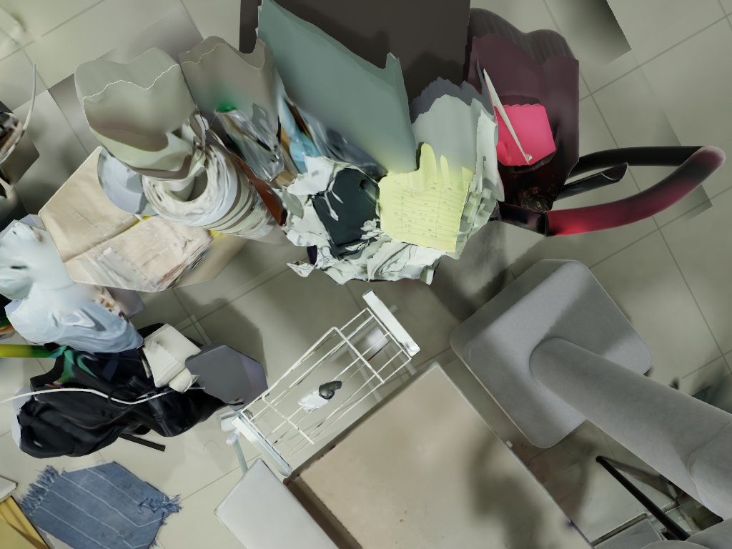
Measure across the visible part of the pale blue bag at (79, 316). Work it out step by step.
Actual span ~ 40.8 cm
Edges: (5, 306), (132, 324)
Span in pixels = sqrt((132 - 5)**2 + (324 - 306)**2) = 128 px
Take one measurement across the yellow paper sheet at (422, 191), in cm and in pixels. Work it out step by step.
Actual span ~ 16.8 cm
Edges: (410, 244), (432, 150)
Span in pixels = sqrt((432 - 410)**2 + (244 - 150)**2) = 97 px
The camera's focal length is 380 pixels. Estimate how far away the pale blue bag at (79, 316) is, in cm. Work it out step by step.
Depth = focal length * actual span / span in pixels = 380 * 40.8 / 128 = 121.1 cm
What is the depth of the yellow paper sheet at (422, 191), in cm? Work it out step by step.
Depth = focal length * actual span / span in pixels = 380 * 16.8 / 97 = 65.8 cm
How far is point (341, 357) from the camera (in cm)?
153.5
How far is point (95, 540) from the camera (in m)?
1.55
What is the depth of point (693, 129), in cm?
150.9
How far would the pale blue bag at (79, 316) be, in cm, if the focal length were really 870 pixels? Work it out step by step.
Depth = focal length * actual span / span in pixels = 870 * 40.8 / 128 = 277.3 cm
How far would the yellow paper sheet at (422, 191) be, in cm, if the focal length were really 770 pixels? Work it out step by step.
Depth = focal length * actual span / span in pixels = 770 * 16.8 / 97 = 133.4 cm
